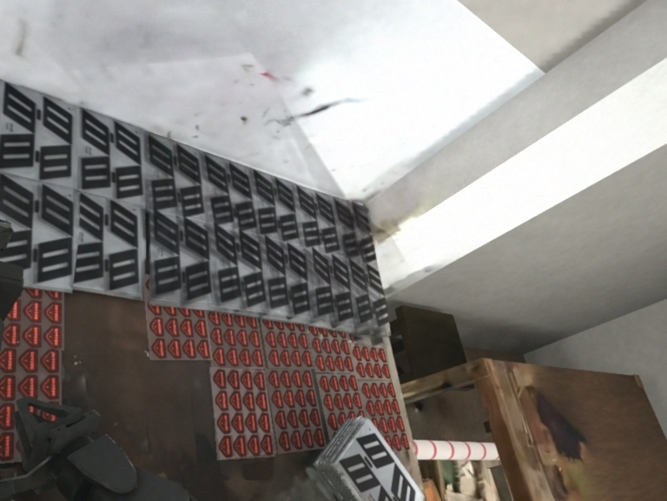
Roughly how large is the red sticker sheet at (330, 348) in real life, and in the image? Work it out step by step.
Physical size ≈ 10.0 cm
Opposite edges: (327, 329), (335, 372)
Apparent size = √((335 − 327)² + (372 − 329)²) = 44 px
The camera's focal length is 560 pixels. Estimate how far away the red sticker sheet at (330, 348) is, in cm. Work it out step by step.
Distance from the camera = focal length × physical size ÷ apparent size = 560 × 10.0 ÷ 44 = 127.3 cm
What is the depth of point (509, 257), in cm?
214.0
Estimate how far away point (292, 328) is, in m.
1.20
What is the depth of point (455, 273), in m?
2.18
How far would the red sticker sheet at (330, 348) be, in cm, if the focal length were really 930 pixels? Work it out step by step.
Distance from the camera = focal length × physical size ÷ apparent size = 930 × 10.0 ÷ 44 = 211.4 cm
